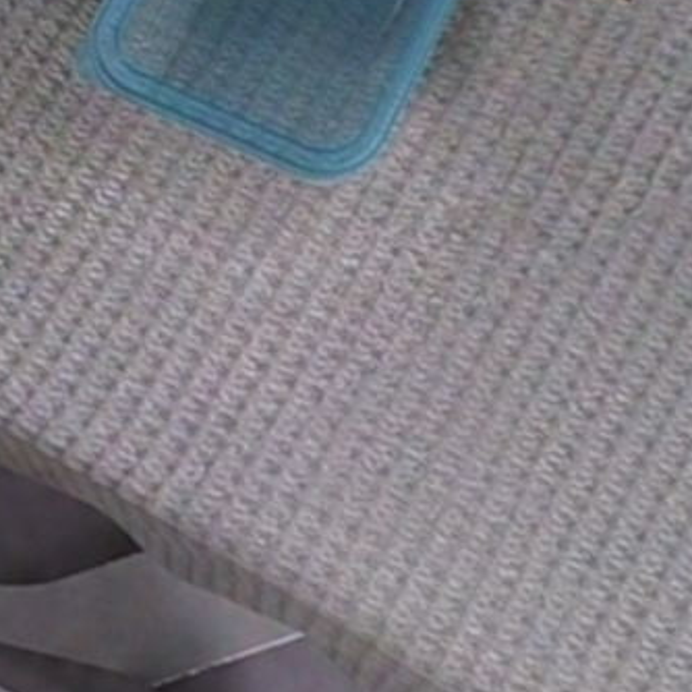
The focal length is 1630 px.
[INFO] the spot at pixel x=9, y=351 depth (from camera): 604 mm
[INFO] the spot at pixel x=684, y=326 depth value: 604 mm
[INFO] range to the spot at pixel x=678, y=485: 591 mm
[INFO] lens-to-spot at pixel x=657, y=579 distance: 584 mm
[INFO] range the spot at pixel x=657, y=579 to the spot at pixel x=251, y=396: 158 mm
